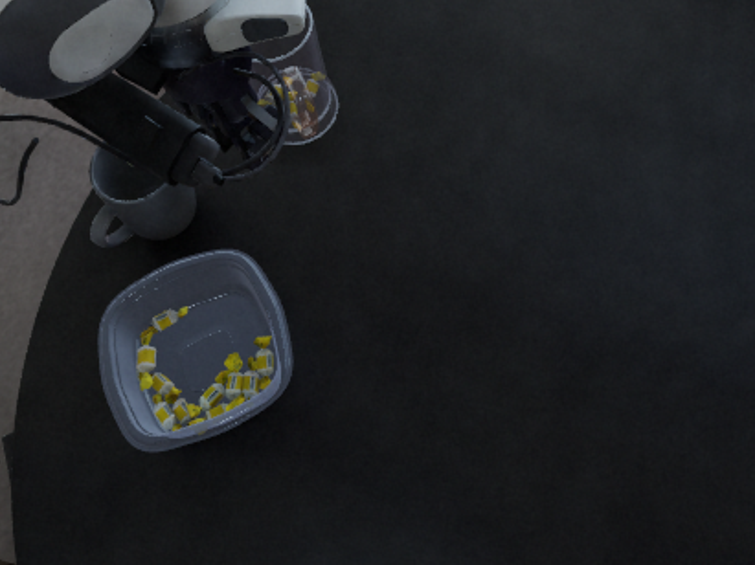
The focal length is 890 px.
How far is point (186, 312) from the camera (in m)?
0.885
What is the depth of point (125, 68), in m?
0.623
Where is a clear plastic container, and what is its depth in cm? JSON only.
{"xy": [232, 285], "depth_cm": 89.9}
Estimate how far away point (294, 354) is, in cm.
86.4
